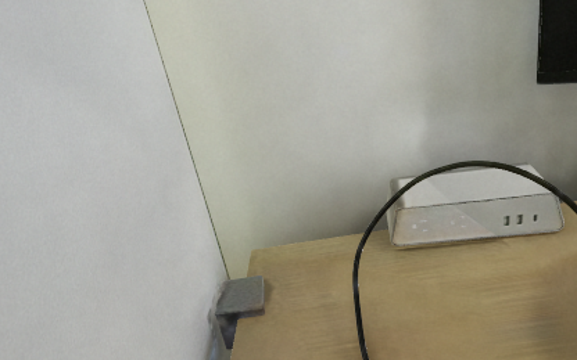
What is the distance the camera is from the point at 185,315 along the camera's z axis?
0.435 meters

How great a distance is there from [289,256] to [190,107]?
235mm

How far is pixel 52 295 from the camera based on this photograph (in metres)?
0.253

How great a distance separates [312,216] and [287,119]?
151 mm

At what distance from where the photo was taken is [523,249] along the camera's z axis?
489 millimetres

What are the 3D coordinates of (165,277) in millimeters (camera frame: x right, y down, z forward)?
(-108, 87, 406)

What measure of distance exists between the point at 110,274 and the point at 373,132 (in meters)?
0.399

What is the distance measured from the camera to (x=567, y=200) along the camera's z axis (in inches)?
13.49

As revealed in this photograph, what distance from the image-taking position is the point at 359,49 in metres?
0.567

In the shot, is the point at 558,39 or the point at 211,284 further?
the point at 211,284

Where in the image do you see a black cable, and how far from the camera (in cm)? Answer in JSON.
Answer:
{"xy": [355, 288], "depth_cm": 41.3}

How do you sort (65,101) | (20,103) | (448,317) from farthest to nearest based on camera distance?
(448,317)
(65,101)
(20,103)

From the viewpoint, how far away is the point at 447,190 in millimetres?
525

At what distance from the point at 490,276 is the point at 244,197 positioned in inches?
13.58

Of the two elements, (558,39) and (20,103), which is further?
(558,39)

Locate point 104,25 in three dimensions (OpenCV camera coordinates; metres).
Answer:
(-0.147, -0.124, 0.374)

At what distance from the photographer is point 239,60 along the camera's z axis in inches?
22.82

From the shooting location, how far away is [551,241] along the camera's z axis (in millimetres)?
492
